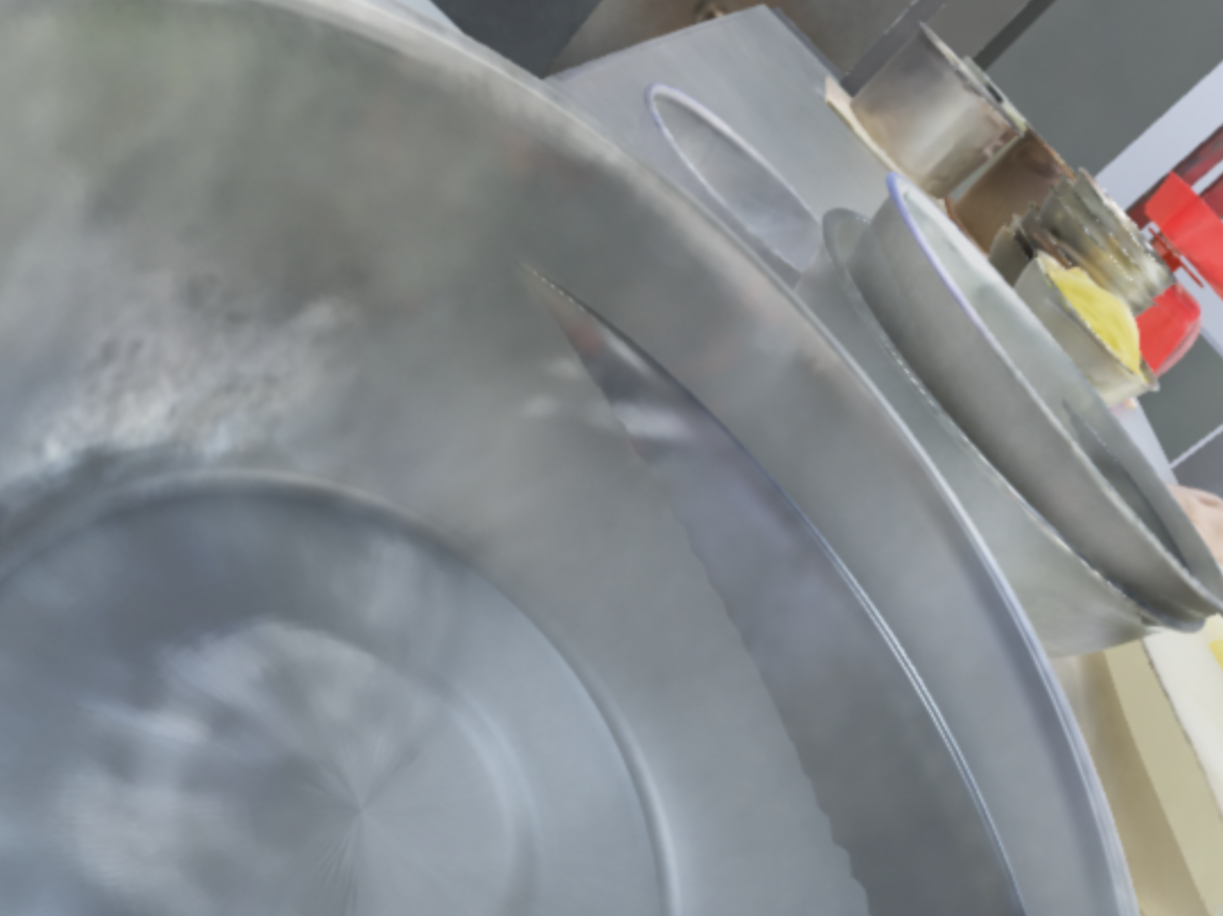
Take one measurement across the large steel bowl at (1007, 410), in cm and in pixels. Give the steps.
Physical size ≈ 19.2 cm
Opposite edges: (870, 220), (1203, 619)
Apparent size = √((1203 - 870)² + (619 - 220)²) = 520 px
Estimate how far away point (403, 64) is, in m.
0.212
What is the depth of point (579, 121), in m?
0.234
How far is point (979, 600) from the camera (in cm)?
24.6
